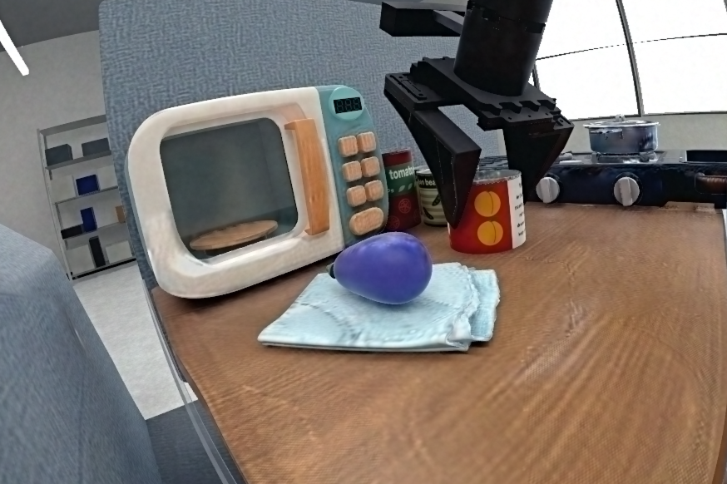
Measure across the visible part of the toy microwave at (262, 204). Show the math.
Real size ≈ 14.4 cm
Opposite edges: (235, 95), (280, 274)
Size in the image = sqrt((280 - 235)^2 + (274 - 95)^2) = 185 px
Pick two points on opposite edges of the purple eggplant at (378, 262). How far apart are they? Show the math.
Real size ≈ 3.9 cm
Opposite edges: (367, 238), (397, 304)
Size in the image = sqrt((397 - 367)^2 + (304 - 238)^2) = 72 px
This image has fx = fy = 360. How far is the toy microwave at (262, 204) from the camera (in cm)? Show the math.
Depth = focal length * real size / size in the image = 360 * 14.4 / 185 = 28.0 cm
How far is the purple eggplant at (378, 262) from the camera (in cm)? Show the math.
Depth = focal length * real size / size in the image = 360 * 3.9 / 72 = 19.5 cm
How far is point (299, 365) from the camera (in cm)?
16.3
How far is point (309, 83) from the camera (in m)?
0.429
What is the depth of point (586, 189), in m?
0.337
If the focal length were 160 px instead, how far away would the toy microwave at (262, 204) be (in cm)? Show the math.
Depth = focal length * real size / size in the image = 160 * 14.4 / 185 = 12.5 cm
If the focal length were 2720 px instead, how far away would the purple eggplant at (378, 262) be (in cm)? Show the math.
Depth = focal length * real size / size in the image = 2720 * 3.9 / 72 = 147.3 cm
